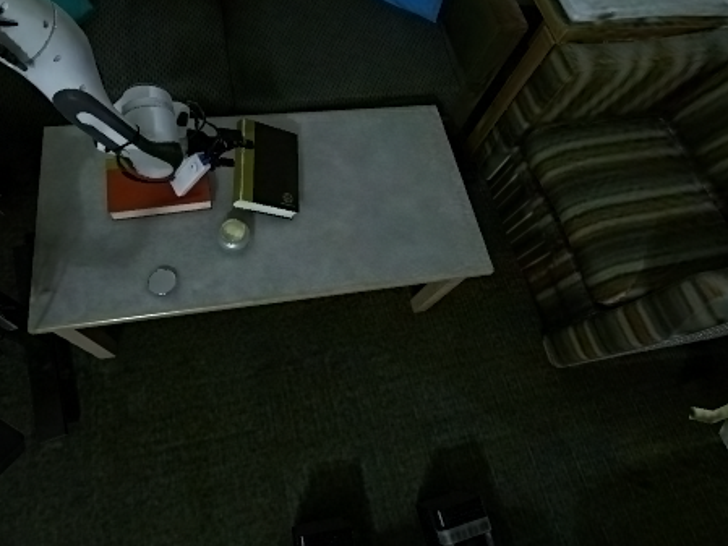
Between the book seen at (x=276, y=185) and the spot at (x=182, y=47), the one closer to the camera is the book seen at (x=276, y=185).
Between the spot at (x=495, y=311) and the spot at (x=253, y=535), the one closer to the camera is the spot at (x=253, y=535).
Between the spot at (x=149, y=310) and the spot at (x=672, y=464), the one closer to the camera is the spot at (x=149, y=310).
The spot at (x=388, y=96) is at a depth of 1.45m.
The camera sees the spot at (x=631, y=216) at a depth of 1.38m.
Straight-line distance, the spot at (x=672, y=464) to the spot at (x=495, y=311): 0.71m.
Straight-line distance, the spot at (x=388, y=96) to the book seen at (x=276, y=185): 0.59m.
